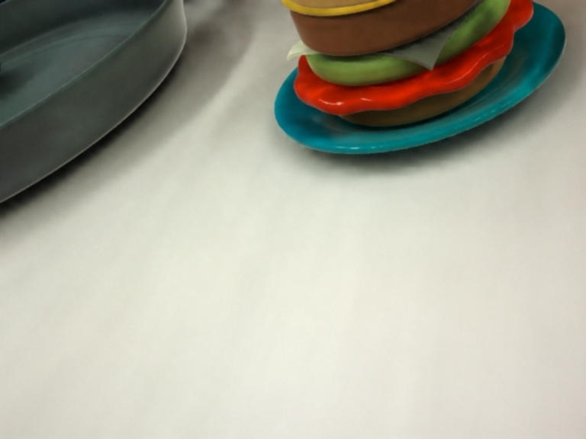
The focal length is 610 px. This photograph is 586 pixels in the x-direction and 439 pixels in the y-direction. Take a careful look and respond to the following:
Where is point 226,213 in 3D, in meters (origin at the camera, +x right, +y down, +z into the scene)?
(-0.021, -0.002, 0.198)

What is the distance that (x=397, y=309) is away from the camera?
5.62 inches

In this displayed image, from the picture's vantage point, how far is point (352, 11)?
0.170 metres

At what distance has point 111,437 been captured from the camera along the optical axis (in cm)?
14.3

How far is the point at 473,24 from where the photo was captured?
178 millimetres

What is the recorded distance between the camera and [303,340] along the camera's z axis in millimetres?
145

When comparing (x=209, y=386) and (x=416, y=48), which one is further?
(x=416, y=48)

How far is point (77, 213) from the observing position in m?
0.232

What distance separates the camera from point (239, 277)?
0.561 feet

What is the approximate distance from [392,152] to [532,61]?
0.165 feet

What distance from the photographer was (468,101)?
0.193 m

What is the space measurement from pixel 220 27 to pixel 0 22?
0.179 meters

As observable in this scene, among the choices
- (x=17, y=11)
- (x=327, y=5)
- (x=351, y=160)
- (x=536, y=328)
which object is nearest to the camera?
(x=536, y=328)

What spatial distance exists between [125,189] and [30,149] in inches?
1.57

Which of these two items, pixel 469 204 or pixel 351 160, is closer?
pixel 469 204

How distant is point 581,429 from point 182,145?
180 mm

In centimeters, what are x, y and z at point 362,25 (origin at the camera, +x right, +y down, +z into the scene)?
(2.0, -5.5, 17.3)

